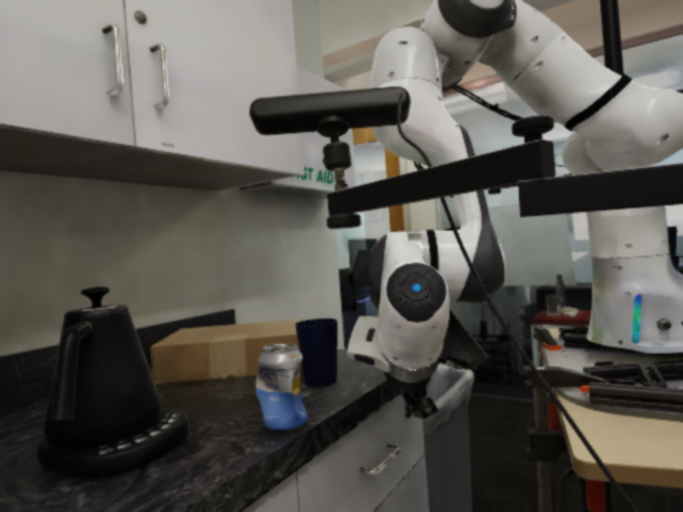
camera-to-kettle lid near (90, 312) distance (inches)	22.8
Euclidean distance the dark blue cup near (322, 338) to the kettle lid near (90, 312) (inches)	15.0
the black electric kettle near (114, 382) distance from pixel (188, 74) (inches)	22.9
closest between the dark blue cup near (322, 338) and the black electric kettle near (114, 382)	black electric kettle
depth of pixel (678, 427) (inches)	20.3
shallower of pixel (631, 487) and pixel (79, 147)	pixel (79, 147)
